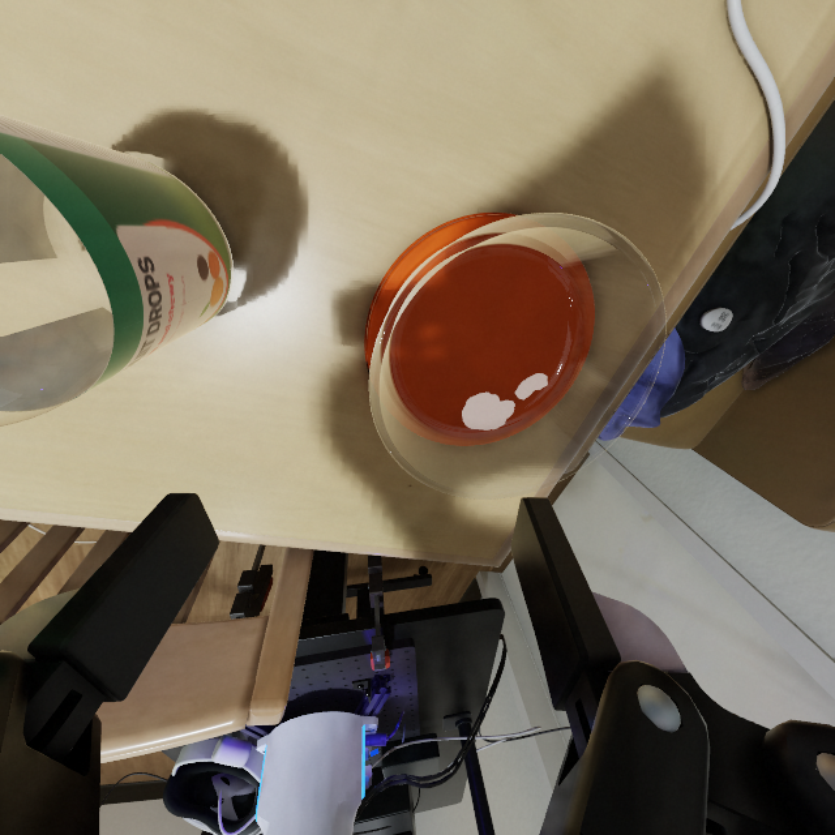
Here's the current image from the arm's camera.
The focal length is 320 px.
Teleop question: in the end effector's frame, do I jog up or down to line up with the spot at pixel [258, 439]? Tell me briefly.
Shift down.

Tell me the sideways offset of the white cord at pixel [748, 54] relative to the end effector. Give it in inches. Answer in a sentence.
Measured sideways from the fingers, the position of the white cord at pixel [748, 54] is 7.2 in to the right.

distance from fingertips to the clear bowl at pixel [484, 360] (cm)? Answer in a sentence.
The gap from the gripper tips to the clear bowl at pixel [484, 360] is around 14.2 cm.

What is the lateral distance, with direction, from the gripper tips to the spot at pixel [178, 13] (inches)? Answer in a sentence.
Seen from the wrist camera, the spot at pixel [178, 13] is offset from the fingertips by 3.3 in to the left.

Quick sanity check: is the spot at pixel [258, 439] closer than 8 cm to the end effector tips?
No

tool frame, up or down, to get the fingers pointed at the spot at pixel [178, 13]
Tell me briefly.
You'd move up.

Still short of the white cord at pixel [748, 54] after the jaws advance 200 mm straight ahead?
No

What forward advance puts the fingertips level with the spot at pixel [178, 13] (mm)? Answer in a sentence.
Depth-wise, along the approach, the spot at pixel [178, 13] lies in front of the fingers by 123 mm.

